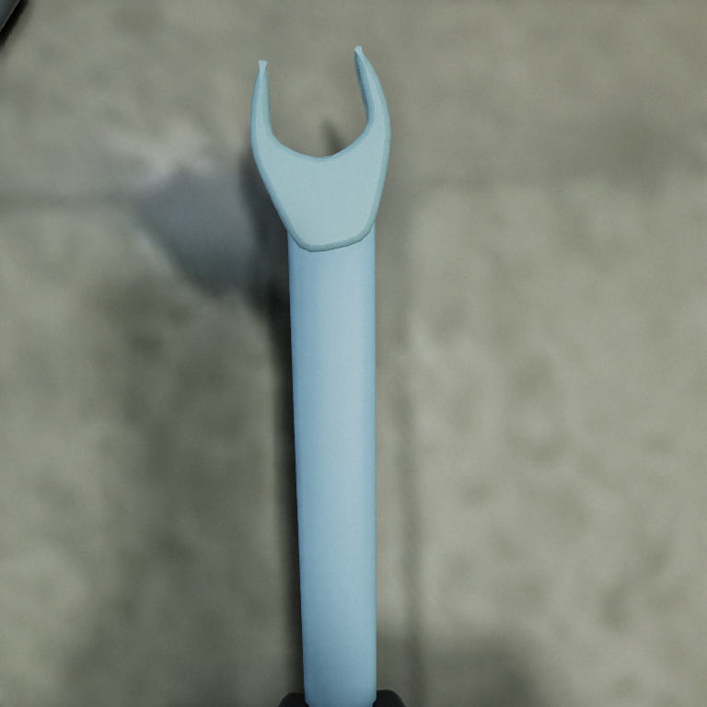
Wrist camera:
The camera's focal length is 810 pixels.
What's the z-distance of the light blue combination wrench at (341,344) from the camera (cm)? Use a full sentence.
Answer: The depth of the light blue combination wrench at (341,344) is 9.7 centimeters.
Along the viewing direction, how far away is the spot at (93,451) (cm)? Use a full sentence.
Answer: In camera coordinates, the spot at (93,451) has a depth of 12.6 centimeters.
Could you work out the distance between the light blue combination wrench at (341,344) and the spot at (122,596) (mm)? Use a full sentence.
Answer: Measured point to point, the light blue combination wrench at (341,344) and the spot at (122,596) are 59 millimeters apart.
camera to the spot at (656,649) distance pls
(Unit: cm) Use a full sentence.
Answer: The spot at (656,649) has a depth from the camera of 12.7 centimeters.
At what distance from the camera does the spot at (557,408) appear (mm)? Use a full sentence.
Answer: The spot at (557,408) appears at a camera distance of 127 millimeters.
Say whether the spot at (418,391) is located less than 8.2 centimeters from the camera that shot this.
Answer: No.
